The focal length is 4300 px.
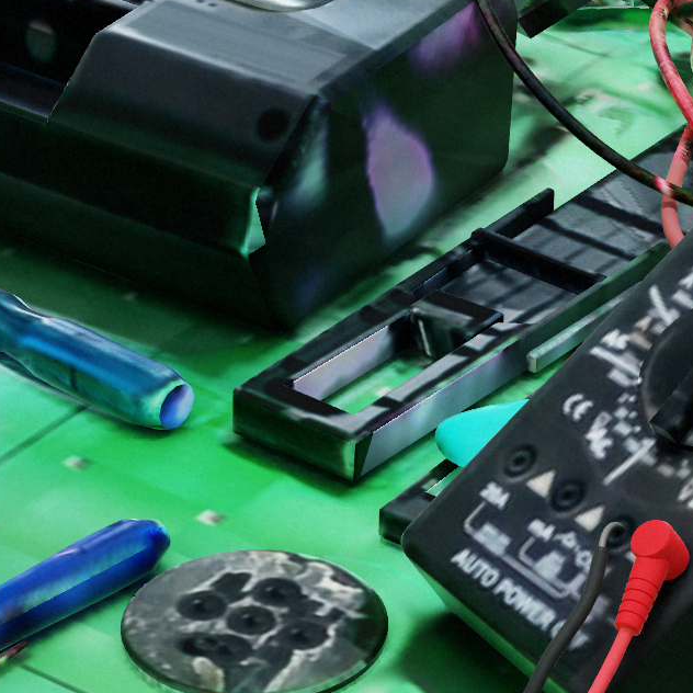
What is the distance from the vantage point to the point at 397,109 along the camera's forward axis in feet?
4.163

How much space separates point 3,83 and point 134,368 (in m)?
0.139

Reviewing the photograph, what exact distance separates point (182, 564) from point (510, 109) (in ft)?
0.804

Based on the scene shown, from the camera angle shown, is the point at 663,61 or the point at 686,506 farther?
the point at 663,61

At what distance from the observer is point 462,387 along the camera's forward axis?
3.989 ft

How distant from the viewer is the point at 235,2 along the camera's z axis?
1.282m

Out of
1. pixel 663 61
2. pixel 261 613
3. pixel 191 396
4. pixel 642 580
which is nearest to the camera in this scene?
pixel 642 580

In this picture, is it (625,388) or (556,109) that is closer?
(625,388)

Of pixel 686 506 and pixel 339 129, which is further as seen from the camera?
pixel 339 129

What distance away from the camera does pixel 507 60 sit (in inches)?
49.96

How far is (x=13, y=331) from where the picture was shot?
1.238m

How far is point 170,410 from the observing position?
3.965ft

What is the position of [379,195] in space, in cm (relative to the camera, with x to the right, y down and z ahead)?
(1.0, -4.5, 127.8)

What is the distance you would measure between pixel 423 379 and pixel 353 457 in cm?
4.0

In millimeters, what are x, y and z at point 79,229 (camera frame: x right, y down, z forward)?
(-79, -35, 1274)

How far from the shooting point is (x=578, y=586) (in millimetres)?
1080

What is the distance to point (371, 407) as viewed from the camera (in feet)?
3.931

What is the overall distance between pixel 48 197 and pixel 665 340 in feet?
0.771

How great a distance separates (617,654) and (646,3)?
0.371m

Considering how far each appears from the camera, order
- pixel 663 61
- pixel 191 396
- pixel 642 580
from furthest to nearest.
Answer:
pixel 663 61
pixel 191 396
pixel 642 580

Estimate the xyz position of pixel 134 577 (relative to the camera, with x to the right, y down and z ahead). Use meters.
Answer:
(-0.056, 0.061, 1.141)

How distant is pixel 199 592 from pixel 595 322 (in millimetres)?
178

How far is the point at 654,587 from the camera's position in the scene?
1057mm
